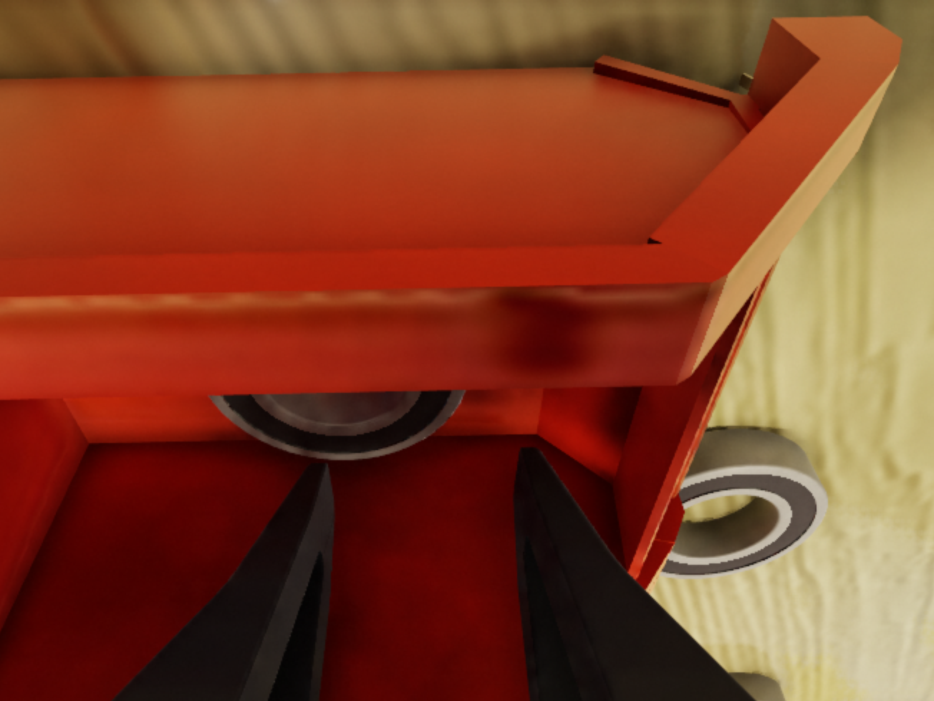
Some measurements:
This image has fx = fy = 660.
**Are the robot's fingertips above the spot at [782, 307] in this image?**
No.

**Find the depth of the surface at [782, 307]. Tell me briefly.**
Its depth is about 142 millimetres.

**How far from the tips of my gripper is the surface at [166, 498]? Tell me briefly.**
About 71 millimetres straight-line.

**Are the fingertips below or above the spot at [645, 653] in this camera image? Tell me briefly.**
The fingertips appear above the spot at [645, 653] in the camera image.

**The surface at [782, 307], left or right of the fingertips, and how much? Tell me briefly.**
77 millimetres to the right or so.

